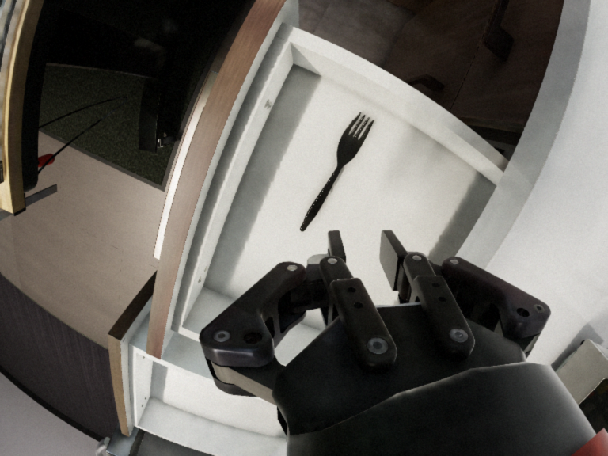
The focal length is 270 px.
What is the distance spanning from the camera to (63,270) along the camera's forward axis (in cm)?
116.7

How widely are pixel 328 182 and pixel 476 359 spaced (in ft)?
0.783

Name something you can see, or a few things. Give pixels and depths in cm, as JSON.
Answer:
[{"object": "black plastic fork", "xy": [352, 148], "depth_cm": 27.9}]

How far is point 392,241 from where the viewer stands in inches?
5.76

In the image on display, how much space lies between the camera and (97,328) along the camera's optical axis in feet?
4.389

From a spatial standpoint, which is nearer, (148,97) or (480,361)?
(480,361)

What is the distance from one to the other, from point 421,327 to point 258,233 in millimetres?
256

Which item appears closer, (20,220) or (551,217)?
(551,217)

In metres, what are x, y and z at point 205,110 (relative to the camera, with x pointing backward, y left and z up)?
(-0.168, 0.067, 0.080)

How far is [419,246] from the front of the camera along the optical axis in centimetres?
32.8

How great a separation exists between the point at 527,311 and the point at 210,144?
7.93 inches

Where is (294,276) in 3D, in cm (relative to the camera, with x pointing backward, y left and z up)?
(-11.2, 0.4, -2.0)

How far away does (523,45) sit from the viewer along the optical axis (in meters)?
0.179

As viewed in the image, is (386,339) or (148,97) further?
(148,97)

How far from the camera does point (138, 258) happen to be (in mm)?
1133

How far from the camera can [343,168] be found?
0.291m

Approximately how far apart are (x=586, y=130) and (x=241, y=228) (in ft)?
1.195

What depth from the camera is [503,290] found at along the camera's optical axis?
91 millimetres
